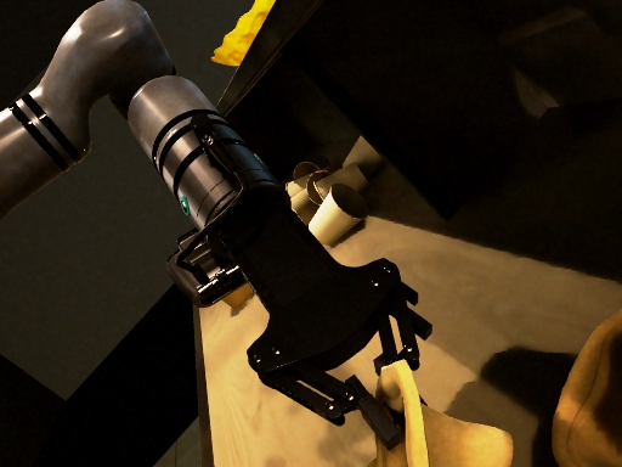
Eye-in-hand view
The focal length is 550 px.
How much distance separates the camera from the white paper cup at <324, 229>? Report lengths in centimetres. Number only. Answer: 89.1
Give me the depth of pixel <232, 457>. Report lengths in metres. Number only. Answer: 0.635
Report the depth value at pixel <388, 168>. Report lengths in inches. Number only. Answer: 38.8
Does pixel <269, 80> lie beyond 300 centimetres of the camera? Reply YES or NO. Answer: NO.
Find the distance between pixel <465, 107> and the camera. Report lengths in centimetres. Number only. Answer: 63.1
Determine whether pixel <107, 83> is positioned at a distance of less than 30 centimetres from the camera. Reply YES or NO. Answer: NO.
